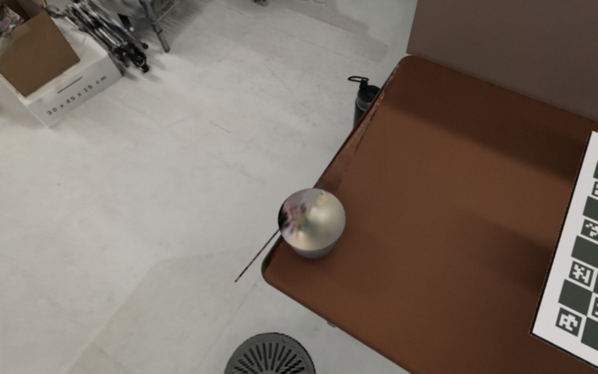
- Can you tell how far the spot at [505, 54] is from the camera?
[1] 32.5cm
[2] 51.8cm
- 2
- Can you tell how far the spot at [521, 52] is from the camera?
[1] 26.7cm
[2] 50.5cm
[3] 95.3cm
- 2
- Can you tell how far the spot at [597, 315] is from the camera?
[1] 120.5cm
[2] 249.9cm
[3] 58.1cm
[4] 28.0cm
- 4
- Can you tell how far the spot at [590, 167] is from the camera?
[1] 16.4cm
[2] 33.7cm
[3] 69.5cm
- 2
- Can you tell how far the spot at [577, 248] is from the camera?
[1] 215.5cm
[2] 30.4cm
[3] 58.4cm
[4] 112.2cm
- 2
- Can you tell how far the spot at [543, 11] is from the camera?
[1] 98.3cm
[2] 45.3cm
[3] 20.8cm
- 2
- From where this photo was taken, how far away is the spot at [536, 312]?
[1] 41.1cm
[2] 20.0cm
[3] 28.6cm
- 3
- how far between the spot at [536, 312] and the spot at [590, 167]
[1] 28.0cm
[2] 14.3cm
- 2
